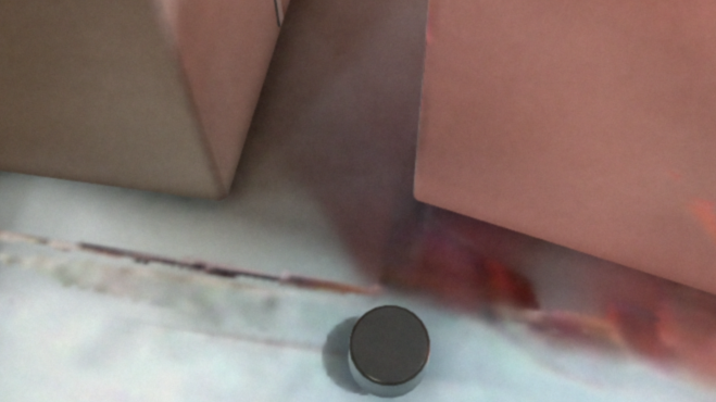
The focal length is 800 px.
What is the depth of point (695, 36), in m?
0.114
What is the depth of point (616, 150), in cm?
14.5
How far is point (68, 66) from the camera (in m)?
0.146
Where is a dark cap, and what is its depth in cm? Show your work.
Position in the image: (389, 347)
Edges: (389, 305), (389, 397)
Apparent size = 397 - 305 = 92 px
True size ≈ 1.9 cm
Distance = focal length · true size / apparent size = 800 · 1.9 / 92 = 16.5 cm
